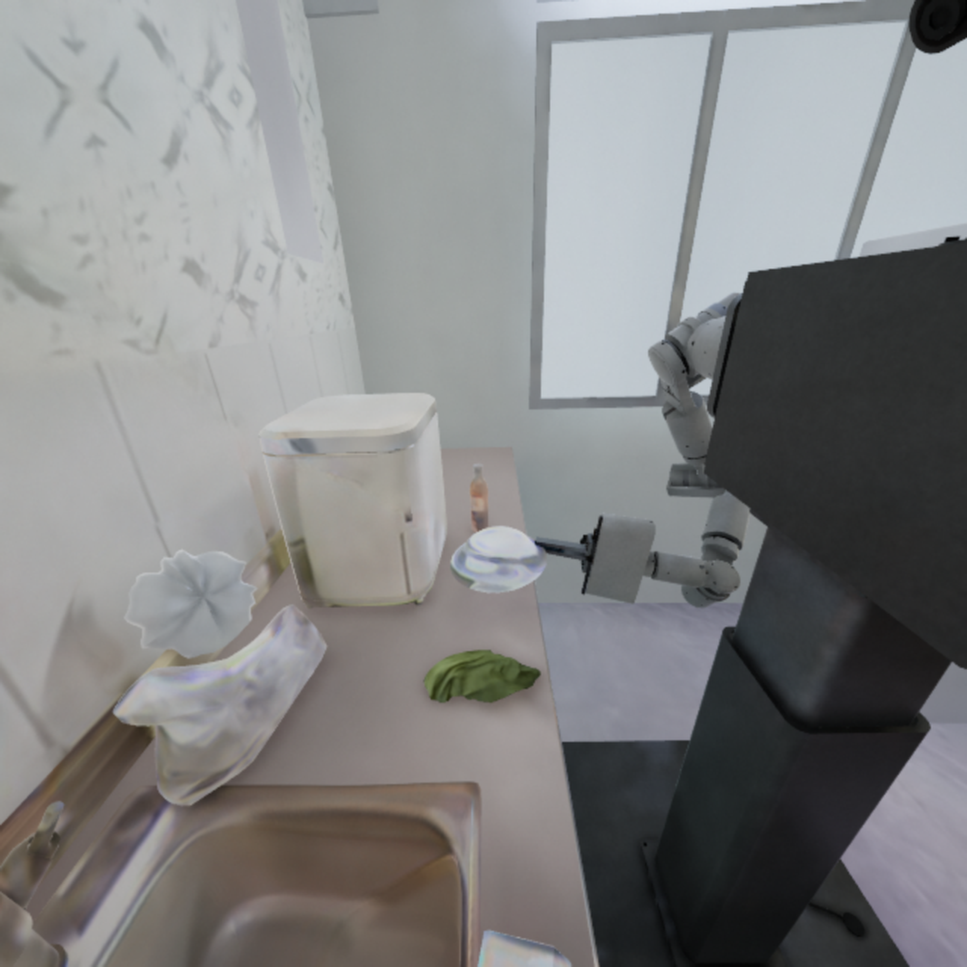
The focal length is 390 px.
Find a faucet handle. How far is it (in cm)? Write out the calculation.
Location: (18, 874)
Edge pixels: (20, 843), (52, 860)
Span in pixels = √((52 - 20)² + (860 - 843)²) = 36 px
Real span ≈ 2.9 cm
Depth = focal length · real span / span in pixels = 390 · 2.9 / 36 = 31.4 cm
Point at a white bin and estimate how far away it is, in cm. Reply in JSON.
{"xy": [352, 479], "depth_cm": 57.8}
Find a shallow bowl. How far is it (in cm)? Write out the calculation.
Location: (484, 550)
Edge pixels: (452, 559), (546, 559)
Span in pixels = 546 - 452 = 94 px
Real span ≈ 16.9 cm
Depth = focal length · real span / span in pixels = 390 · 16.9 / 94 = 70.1 cm
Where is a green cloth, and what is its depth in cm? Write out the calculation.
Location: (457, 677)
Edge pixels: (426, 676), (539, 676)
Span in pixels = 539 - 426 = 113 px
Real span ≈ 15.8 cm
Depth = focal length · real span / span in pixels = 390 · 15.8 / 113 = 54.5 cm
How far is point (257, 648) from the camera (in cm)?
47.6
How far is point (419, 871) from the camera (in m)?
0.409
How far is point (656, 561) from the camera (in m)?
0.676
